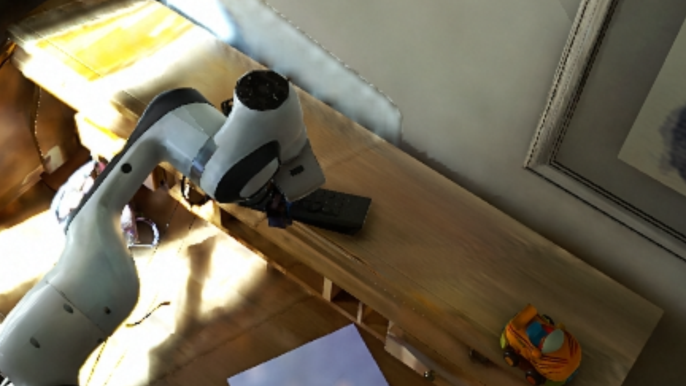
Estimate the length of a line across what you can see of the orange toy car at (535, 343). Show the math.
Actual size ~ 12.4 cm
Opposite edges: (509, 320), (573, 376)
Apparent size = sqrt((573 - 509)**2 + (376 - 320)**2) = 85 px
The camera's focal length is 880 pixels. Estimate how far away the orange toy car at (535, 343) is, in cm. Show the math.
Depth = focal length * actual size / apparent size = 880 * 12.4 / 85 = 128.4 cm
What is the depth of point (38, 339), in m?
1.017
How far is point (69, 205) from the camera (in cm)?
183.1
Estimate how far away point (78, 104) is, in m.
1.626
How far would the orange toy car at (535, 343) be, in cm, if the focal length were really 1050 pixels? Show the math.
Depth = focal length * actual size / apparent size = 1050 * 12.4 / 85 = 153.2 cm
